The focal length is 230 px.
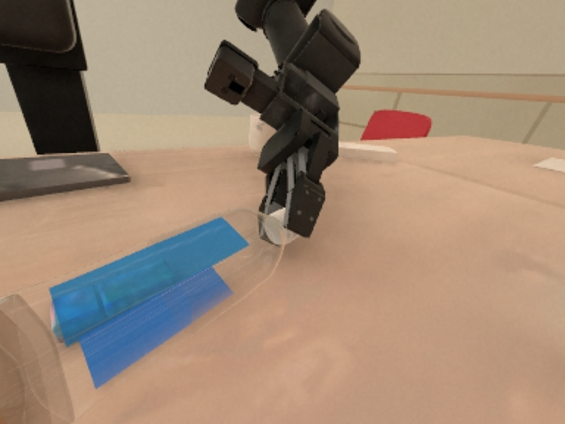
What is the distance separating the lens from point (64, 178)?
30.7 cm

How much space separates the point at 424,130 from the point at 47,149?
66.43 inches

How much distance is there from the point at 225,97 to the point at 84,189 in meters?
0.261

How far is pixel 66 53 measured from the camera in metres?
0.480

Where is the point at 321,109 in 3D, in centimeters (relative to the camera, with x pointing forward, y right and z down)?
(32.9, 5.1, -14.2)

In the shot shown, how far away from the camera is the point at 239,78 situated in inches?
9.43

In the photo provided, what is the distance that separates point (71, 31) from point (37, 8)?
0.182ft

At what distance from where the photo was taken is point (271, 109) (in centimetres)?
27.5

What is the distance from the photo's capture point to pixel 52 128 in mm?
550

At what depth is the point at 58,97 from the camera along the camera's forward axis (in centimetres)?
53.3

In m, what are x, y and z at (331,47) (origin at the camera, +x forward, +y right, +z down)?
(0.314, 0.062, -0.216)

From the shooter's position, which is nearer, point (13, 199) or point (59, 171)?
point (13, 199)

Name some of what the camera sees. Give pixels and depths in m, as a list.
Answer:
- clear bottle (49, 364): 0.078 m

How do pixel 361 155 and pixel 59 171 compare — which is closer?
pixel 59 171

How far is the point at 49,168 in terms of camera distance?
0.330 meters

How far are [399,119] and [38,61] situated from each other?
1698 mm

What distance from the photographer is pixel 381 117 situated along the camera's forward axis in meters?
1.638

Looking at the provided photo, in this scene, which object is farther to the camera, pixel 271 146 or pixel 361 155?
pixel 361 155
